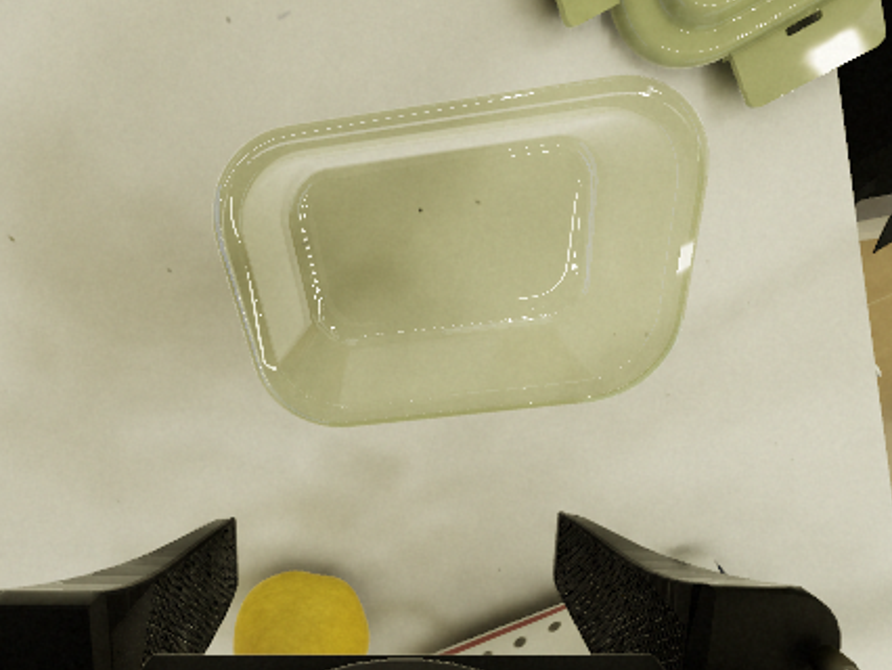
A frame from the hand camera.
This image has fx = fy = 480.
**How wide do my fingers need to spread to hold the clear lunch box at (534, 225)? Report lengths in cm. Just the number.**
9.5

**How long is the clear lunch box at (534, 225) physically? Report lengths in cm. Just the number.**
13.7

